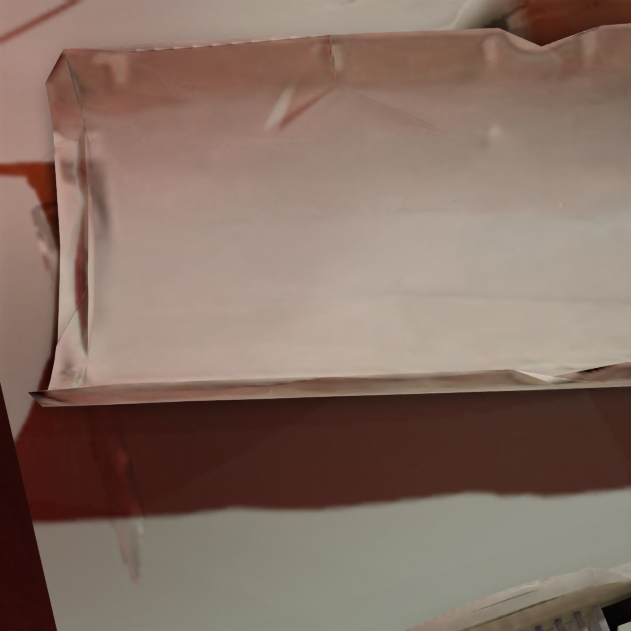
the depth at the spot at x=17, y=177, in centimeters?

Around 65.5 cm.

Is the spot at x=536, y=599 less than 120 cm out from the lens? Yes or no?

Yes

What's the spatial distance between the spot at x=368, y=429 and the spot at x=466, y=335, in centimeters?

That's roughly 3.3 cm.

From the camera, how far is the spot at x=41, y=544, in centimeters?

About 61.8 cm from the camera.

